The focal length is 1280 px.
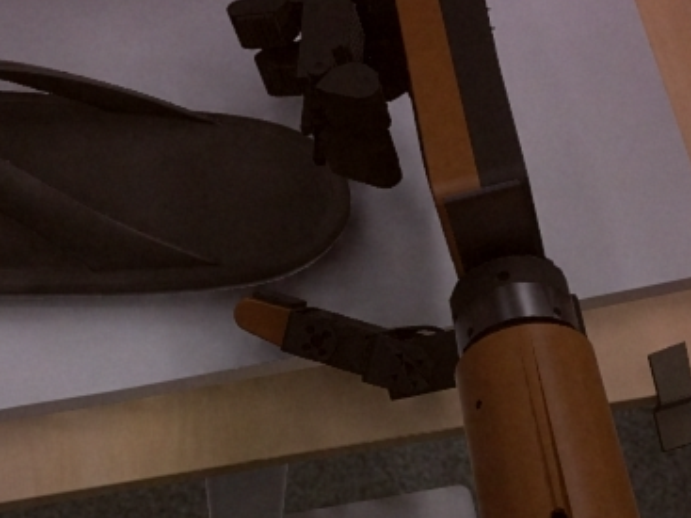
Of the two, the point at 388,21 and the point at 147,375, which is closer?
the point at 388,21

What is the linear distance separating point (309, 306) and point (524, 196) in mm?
220

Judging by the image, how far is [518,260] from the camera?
467 millimetres

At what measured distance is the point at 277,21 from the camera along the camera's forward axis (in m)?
0.639

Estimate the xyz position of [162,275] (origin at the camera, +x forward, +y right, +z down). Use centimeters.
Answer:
(62.1, -8.9, 0.8)

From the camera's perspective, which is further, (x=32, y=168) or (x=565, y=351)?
(x=32, y=168)

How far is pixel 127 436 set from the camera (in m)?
0.630

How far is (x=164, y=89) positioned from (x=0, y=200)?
5.05 inches

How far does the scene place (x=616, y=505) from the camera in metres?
0.402

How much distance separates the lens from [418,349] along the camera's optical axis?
56.9 centimetres

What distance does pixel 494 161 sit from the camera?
17.48 inches

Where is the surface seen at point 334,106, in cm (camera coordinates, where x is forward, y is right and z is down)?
(51.0, -0.5, -6.1)

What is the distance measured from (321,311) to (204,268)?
6.3 cm

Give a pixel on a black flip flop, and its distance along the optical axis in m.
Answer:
(168, 217), 0.633 m

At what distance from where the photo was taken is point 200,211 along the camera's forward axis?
0.636 metres

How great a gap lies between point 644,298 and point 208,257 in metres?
0.235

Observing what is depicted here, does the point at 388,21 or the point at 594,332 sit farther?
the point at 594,332

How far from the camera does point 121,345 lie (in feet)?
2.065
